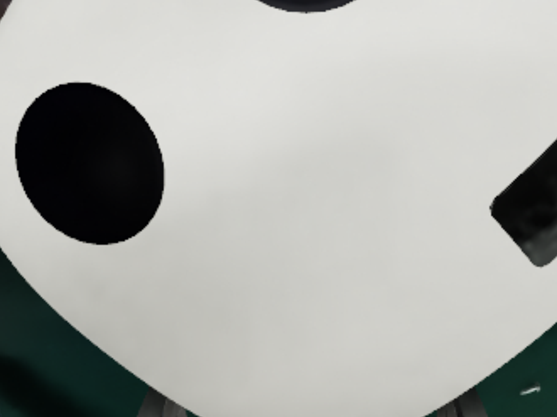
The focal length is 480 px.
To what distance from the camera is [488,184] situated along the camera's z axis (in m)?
0.063

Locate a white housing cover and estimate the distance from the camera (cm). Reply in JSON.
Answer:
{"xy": [260, 218], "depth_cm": 6.7}

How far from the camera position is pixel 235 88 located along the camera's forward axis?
0.060 metres

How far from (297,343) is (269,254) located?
17 millimetres

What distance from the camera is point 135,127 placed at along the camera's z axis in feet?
0.204

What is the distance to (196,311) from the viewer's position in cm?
7.5

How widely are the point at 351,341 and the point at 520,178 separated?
0.121 feet

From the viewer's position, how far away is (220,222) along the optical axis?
2.66 inches

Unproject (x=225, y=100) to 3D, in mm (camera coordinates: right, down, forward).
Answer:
(-7, -14, 60)

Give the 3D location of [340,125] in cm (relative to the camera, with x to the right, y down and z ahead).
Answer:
(0.8, -1.1, 6.1)

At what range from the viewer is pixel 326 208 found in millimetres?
66

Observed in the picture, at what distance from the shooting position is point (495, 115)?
59 mm

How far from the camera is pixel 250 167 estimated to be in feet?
0.210
